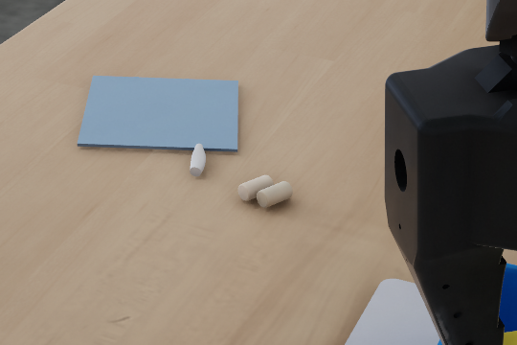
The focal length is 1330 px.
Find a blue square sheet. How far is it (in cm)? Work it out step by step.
Position in the image: (137, 126)
Opposite edges: (85, 110), (237, 116)
Apparent size = √((237 - 85)² + (116 - 110)²) = 152 px
True size ≈ 7.6 cm
Distance from the camera = focal length · true size / apparent size = 1330 · 7.6 / 152 = 66.5 cm
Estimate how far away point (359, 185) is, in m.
0.605
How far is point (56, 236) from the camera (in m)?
0.560
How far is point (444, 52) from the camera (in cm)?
73.9
